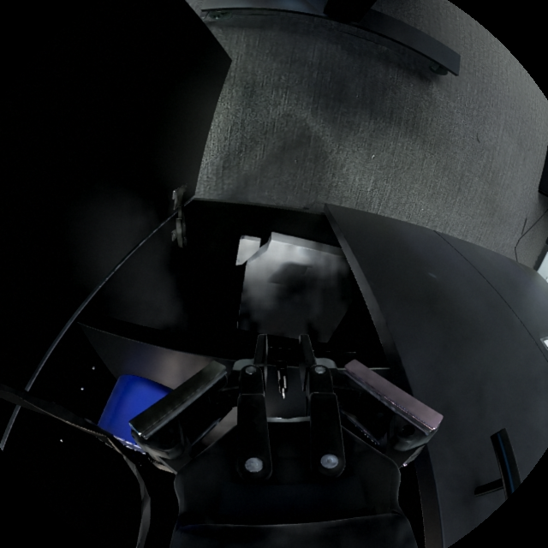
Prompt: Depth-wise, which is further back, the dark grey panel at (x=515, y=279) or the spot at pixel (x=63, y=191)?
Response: The dark grey panel at (x=515, y=279)

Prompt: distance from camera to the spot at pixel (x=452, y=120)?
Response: 14.9 in

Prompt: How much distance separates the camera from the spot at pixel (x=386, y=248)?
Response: 12.3 in

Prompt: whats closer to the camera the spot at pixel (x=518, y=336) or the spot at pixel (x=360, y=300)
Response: The spot at pixel (x=518, y=336)

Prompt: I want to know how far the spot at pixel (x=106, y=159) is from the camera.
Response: 5.5 in

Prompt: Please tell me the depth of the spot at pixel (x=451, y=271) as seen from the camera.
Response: 11.4 in

